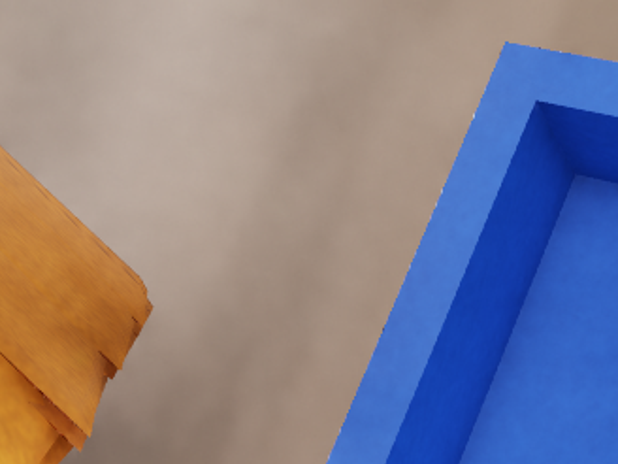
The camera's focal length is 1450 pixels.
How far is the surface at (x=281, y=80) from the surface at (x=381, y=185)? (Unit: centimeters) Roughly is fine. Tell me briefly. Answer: ~8 cm
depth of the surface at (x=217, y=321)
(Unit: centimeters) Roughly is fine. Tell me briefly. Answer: Depth: 65 cm.
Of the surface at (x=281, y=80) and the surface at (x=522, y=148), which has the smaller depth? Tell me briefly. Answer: It's the surface at (x=522, y=148).
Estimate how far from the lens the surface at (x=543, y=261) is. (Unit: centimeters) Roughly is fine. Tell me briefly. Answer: Depth: 59 cm.
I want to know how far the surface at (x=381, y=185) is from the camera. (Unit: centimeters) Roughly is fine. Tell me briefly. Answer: That's 65 cm.
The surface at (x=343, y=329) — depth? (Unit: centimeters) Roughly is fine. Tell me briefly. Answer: About 62 cm.
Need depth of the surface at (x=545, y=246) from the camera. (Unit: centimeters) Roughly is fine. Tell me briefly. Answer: I'd estimate 59 cm.
